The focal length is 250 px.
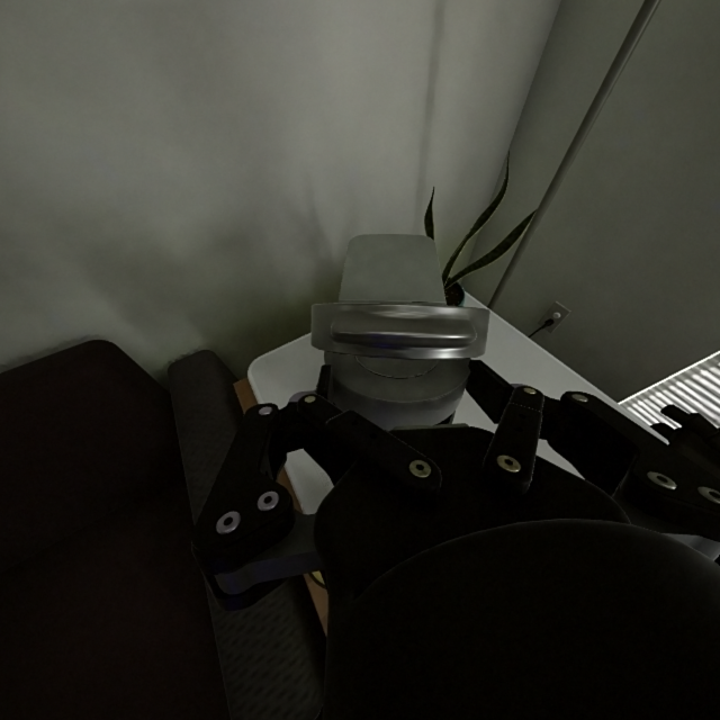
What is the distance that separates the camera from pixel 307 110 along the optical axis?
478 mm

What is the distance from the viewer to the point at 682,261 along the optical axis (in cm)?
59.3

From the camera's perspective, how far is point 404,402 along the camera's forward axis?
13.3 centimetres

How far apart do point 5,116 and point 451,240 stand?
3.517ft

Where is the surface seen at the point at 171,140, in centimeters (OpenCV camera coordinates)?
(-31.6, -36.9, 41.2)

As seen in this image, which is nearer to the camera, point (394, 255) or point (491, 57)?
point (394, 255)

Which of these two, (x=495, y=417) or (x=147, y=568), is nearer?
(x=495, y=417)

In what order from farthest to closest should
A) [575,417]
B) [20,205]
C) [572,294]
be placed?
[572,294] > [20,205] > [575,417]

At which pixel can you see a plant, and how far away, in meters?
[452, 299], 0.539 meters

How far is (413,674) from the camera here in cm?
2.8

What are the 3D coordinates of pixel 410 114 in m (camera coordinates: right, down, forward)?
(0.118, -0.581, 0.580)

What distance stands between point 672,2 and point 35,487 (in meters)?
1.559

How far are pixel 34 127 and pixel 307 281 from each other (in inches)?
20.13

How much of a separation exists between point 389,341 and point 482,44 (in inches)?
34.71

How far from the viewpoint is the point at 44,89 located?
324mm

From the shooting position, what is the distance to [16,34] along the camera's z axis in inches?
11.48

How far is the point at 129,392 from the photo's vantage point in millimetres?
517

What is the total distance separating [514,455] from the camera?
7.2cm

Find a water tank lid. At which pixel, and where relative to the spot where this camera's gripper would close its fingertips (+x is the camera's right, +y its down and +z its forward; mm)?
[389, 254], offset (11, -132, 128)
